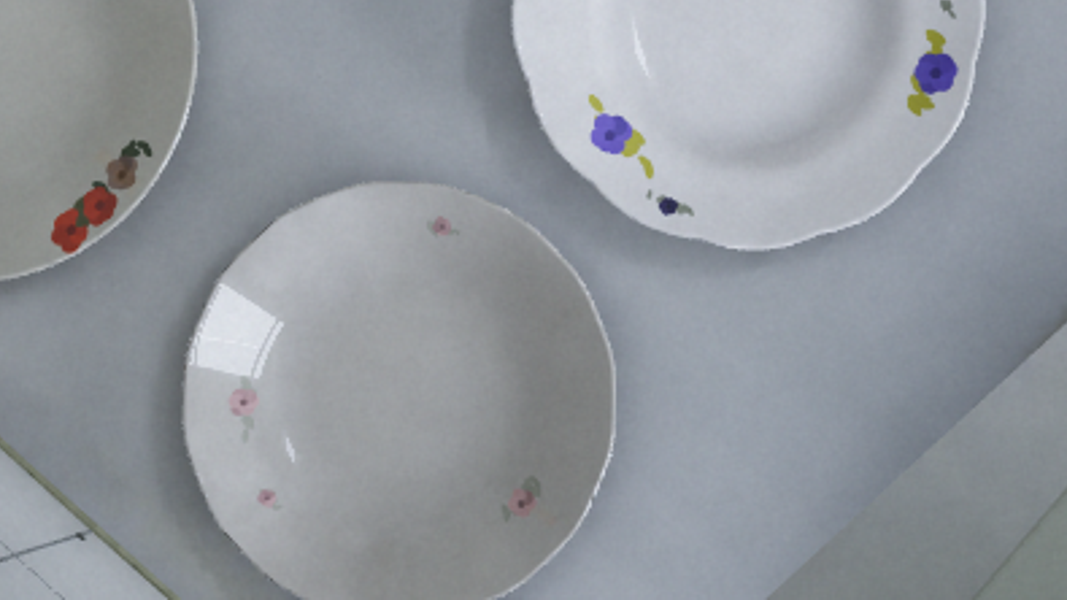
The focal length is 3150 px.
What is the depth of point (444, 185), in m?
1.359
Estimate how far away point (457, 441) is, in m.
1.374
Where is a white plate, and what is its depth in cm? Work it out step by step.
Pixel: (328, 455)
Edge pixels: (184, 390), (615, 390)
Span in pixels = 615 - 184 = 431 px
True span ≈ 18.6 cm
Distance from the camera = focal length * true span / span in pixels = 3150 * 18.6 / 431 = 135.9 cm
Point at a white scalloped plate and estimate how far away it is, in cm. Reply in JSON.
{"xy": [679, 39], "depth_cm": 137.7}
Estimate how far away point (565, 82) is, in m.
1.356
